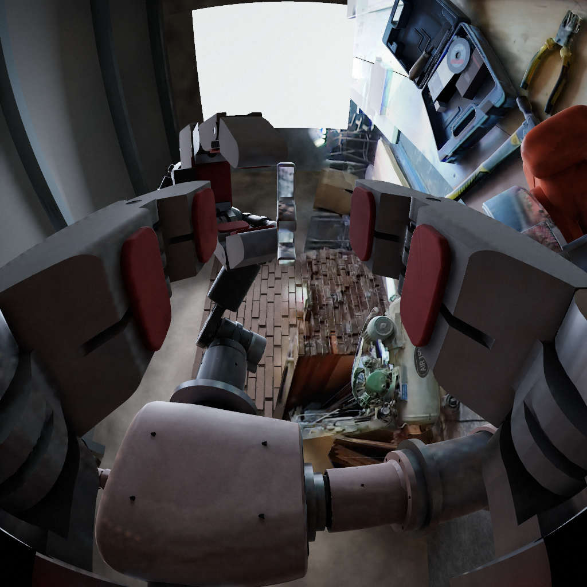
Could you figure out which of the grey cutting disc at (462, 61) and the brown handled chisel at (413, 71) is farther away?
The brown handled chisel.
Pick the nearer of the pliers at (550, 104) and the surface at (246, 230).
The surface at (246, 230).
Which is farther from the spot the photo was taken from, the surface at (229, 168) or the surface at (214, 371)?
The surface at (214, 371).
Please estimate how far the grey cutting disc at (462, 61) lies from the brown handled chisel at (413, 71). [centimeters]
18.3 cm.
does the surface at (218, 195) exceed 70 cm in distance from the camera
No.
